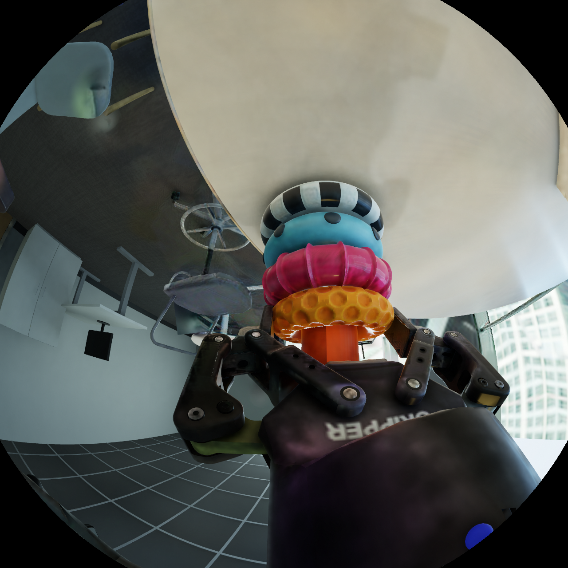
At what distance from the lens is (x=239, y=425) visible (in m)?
0.06

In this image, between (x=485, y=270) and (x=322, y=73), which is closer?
(x=322, y=73)

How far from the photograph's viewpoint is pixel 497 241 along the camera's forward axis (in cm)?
18.8

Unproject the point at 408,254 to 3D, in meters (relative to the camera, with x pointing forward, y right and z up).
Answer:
(0.234, 0.146, 0.035)

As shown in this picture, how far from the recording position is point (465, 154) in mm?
108

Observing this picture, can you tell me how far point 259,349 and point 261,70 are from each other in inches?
5.71

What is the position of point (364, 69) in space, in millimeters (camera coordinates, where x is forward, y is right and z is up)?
(75, 43, 115)

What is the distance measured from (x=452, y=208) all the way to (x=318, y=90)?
0.16m

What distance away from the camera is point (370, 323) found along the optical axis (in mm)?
121

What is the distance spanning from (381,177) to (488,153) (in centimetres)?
9.8

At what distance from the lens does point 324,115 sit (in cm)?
10.6

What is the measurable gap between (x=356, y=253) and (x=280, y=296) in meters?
0.06

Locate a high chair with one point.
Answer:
(192,293)

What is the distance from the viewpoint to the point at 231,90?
0.09 metres

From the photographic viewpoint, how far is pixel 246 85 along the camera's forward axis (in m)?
0.09

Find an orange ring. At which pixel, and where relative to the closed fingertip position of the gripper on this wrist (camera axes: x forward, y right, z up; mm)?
[320, 309], offset (-50, -15, 7)

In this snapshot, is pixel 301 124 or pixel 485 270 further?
pixel 485 270

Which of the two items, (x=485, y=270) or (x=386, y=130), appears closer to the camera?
(x=386, y=130)

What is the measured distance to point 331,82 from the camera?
0.09 meters
